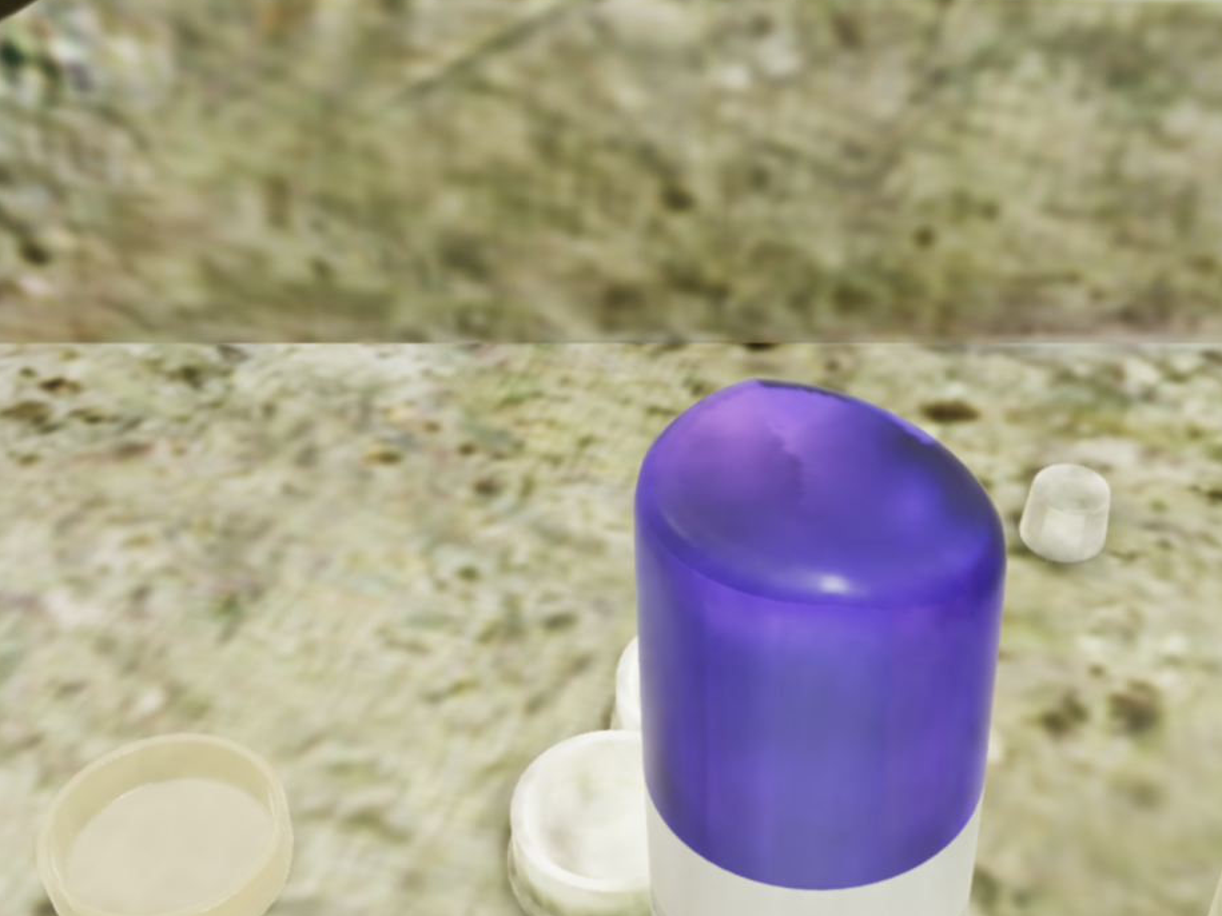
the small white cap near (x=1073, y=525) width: 0.6 inches.
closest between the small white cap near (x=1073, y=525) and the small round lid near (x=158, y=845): The small round lid.
